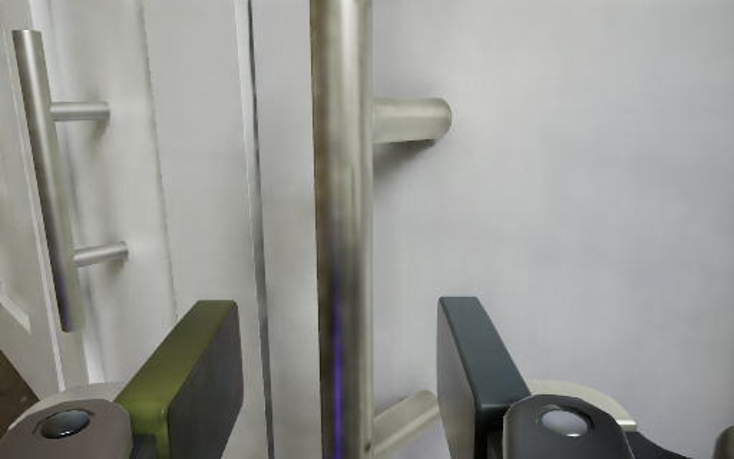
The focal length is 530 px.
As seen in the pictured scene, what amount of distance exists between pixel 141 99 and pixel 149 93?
10 millimetres

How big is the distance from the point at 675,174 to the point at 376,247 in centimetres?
7.6

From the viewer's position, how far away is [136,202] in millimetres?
280

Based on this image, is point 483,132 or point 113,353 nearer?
point 483,132

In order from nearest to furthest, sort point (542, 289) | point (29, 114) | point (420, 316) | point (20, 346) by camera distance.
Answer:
point (542, 289) → point (420, 316) → point (29, 114) → point (20, 346)

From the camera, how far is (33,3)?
316 millimetres

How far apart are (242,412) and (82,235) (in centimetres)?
20.7

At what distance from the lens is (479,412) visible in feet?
0.21

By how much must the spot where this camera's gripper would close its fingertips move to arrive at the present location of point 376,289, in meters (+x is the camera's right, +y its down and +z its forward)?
(0.008, -0.006, 0.049)

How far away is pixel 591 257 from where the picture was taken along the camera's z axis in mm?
105

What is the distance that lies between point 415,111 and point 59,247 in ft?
0.77

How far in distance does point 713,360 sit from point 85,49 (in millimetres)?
317

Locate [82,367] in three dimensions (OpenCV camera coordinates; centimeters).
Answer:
(-20.3, 9.8, 38.0)

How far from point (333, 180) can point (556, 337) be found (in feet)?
0.19

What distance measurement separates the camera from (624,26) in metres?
0.09

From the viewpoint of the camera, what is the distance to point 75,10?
0.958ft

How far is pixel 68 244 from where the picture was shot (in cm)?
27.6

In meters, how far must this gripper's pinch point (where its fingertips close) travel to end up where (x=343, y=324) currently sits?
0.008

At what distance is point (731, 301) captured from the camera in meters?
0.09

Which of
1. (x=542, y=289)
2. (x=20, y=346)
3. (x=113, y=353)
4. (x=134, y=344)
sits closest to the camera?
(x=542, y=289)

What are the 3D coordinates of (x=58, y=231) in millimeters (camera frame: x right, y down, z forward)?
(-157, 1, 272)

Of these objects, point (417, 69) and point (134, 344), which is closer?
point (417, 69)

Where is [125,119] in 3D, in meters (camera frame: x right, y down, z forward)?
(-0.123, -0.056, 0.271)

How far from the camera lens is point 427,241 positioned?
134 mm

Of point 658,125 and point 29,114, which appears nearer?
point 658,125

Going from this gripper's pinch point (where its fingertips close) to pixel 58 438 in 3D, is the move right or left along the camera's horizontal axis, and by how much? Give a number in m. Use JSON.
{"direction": "left", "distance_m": 0.025}

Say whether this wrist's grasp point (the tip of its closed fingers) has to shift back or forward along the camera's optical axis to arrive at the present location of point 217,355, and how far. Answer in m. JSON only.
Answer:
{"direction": "back", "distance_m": 0.018}
